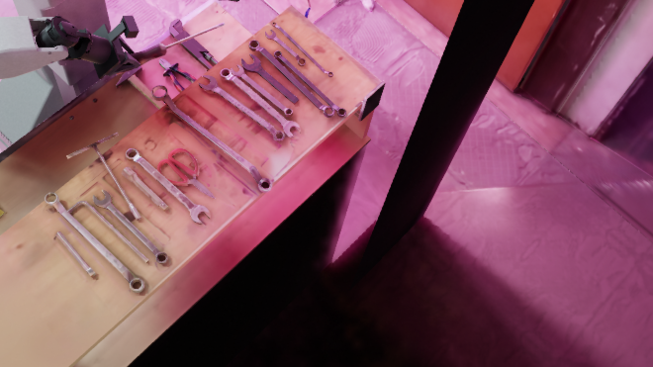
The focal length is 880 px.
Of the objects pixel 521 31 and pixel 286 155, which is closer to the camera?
pixel 286 155

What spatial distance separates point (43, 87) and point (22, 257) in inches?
48.24

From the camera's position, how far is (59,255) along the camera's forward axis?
6.117ft

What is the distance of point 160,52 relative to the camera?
1.980 m

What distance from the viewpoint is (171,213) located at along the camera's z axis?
192.5cm

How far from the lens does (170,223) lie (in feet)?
6.286

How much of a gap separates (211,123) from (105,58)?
0.912ft

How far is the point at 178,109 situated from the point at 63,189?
30.6 cm

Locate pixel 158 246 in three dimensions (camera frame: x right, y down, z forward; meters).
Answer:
(-0.356, 0.134, 1.892)

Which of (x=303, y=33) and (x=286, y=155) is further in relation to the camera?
(x=303, y=33)

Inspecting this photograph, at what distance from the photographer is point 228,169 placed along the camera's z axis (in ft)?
6.495

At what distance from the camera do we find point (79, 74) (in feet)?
8.450

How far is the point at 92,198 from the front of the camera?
1922 millimetres

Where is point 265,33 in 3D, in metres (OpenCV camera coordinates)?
(-0.148, -0.366, 2.131)

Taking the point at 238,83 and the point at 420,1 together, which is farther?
the point at 420,1

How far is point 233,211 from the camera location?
76.40 inches

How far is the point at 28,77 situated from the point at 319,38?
1268mm
